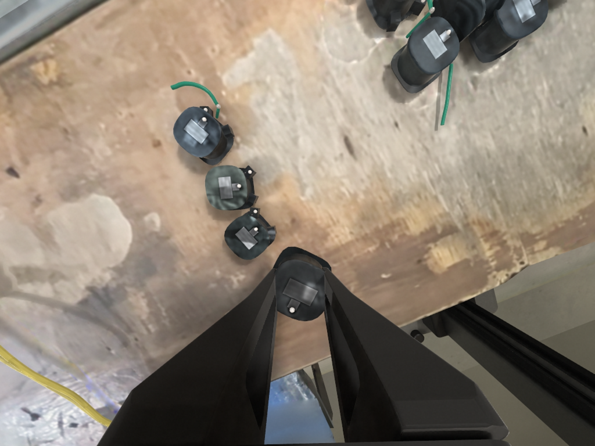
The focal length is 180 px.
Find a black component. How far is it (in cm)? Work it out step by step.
Position in the image: (309, 284)
Edge pixels: (293, 318), (305, 250)
Span in the image = √((305 - 293)² + (318 - 250)²) = 69 px
Real span ≈ 3.9 cm
Distance from the camera = focal length × real span / span in the image = 180 × 3.9 / 69 = 10.2 cm
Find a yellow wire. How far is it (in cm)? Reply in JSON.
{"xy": [65, 392], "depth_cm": 15.6}
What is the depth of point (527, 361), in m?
0.416
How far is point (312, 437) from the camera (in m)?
0.475
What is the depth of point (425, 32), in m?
0.128
